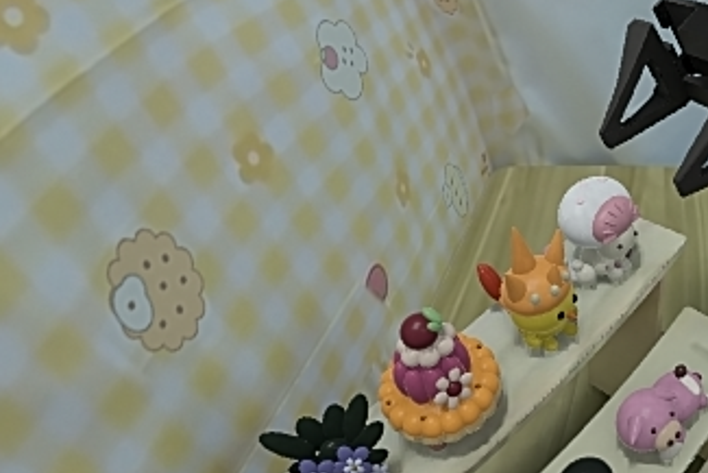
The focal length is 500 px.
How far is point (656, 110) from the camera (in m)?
0.259
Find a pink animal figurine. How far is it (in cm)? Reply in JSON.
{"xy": [645, 413], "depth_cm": 21.8}
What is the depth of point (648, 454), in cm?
23.1
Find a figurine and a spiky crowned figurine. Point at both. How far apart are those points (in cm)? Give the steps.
Figurine: pixel (458, 378), depth ≈ 20.4 cm
Spiky crowned figurine: pixel (554, 297), depth ≈ 21.9 cm
Offset in the image plane ≈ 5.9 cm
Depth offset = 21.9 - 20.4 = 1.5 cm
Total distance = sqrt(offset in the image plane^2 + depth offset^2) = sqrt(5.9^2 + 1.5^2) = 6.1 cm
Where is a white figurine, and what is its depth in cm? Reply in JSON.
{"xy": [597, 229], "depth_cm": 23.6}
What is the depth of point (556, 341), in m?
0.238
